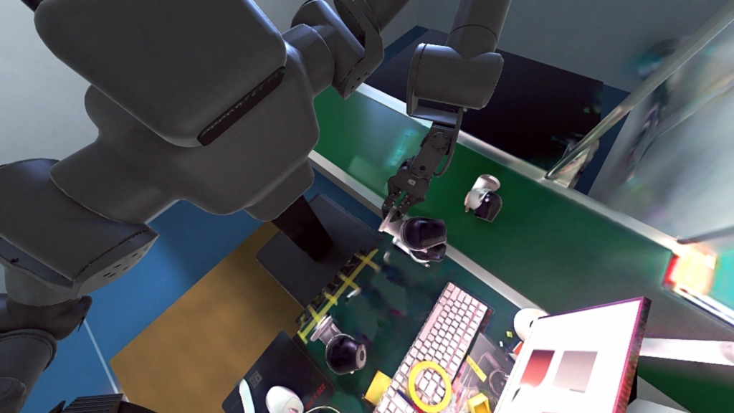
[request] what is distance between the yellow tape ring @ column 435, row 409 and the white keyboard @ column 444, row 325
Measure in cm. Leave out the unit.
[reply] 18.8
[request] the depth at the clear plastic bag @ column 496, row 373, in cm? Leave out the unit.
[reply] 57.7
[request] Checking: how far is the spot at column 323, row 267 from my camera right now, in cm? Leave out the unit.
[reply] 122.8
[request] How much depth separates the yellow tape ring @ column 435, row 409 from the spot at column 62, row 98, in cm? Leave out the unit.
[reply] 58.7
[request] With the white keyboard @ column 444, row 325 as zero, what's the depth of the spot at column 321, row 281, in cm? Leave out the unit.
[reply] 56.7
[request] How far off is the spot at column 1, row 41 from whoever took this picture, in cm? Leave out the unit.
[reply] 92.9
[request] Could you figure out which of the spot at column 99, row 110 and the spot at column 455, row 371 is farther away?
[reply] spot at column 455, row 371
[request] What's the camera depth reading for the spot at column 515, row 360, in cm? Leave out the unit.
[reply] 59.9
